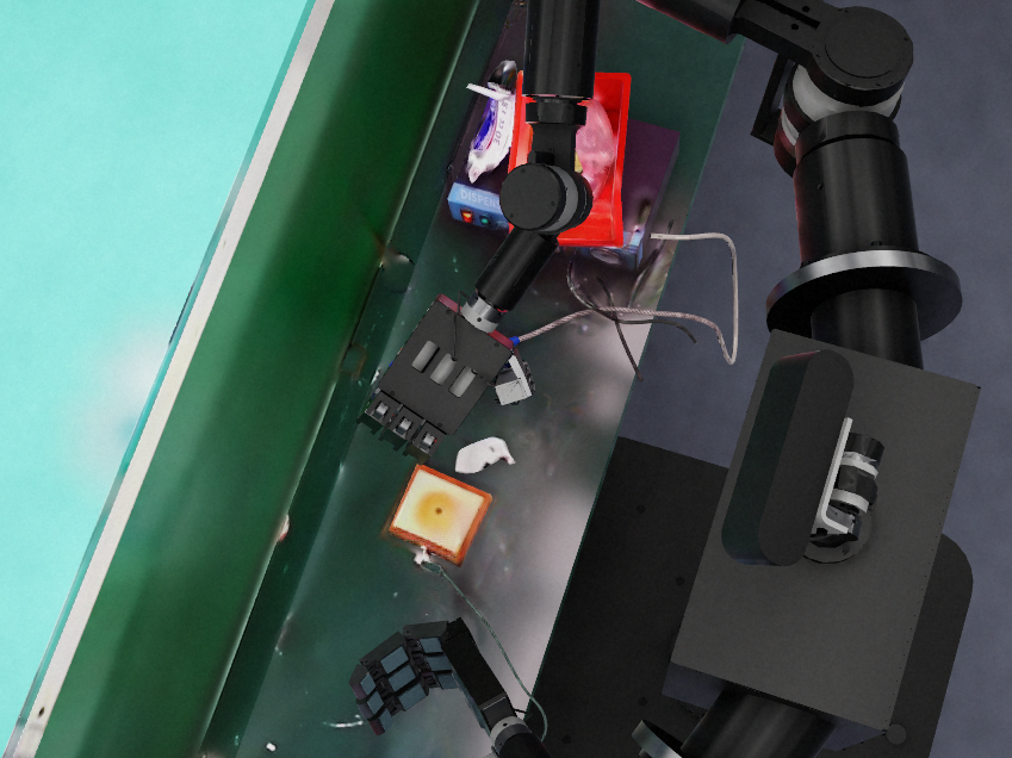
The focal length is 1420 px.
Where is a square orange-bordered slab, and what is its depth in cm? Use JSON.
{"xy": [435, 527], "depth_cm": 176.8}
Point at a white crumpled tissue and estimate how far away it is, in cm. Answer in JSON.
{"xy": [489, 453], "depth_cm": 179.2}
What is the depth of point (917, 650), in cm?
205.3
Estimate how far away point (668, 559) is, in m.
2.126
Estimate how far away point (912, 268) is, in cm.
117.3
